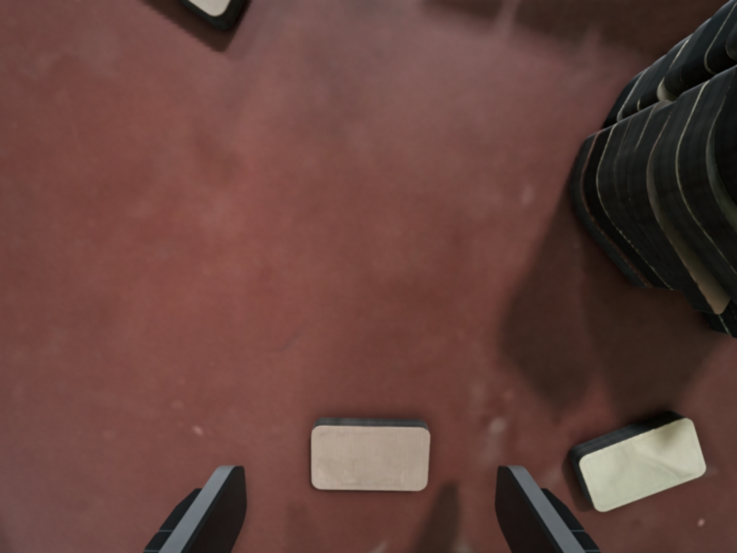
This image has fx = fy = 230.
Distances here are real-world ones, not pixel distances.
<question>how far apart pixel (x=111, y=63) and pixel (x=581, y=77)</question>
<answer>Roughly 16.5 cm.</answer>
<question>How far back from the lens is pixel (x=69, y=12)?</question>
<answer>Roughly 7.9 cm.</answer>
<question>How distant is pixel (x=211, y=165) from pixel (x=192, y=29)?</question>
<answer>Roughly 4.5 cm.</answer>
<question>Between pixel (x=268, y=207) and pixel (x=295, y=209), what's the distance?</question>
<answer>Roughly 1.0 cm.</answer>
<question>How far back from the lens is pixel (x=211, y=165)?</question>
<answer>Roughly 8.5 cm.</answer>
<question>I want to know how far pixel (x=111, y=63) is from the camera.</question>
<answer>Roughly 8.1 cm.</answer>
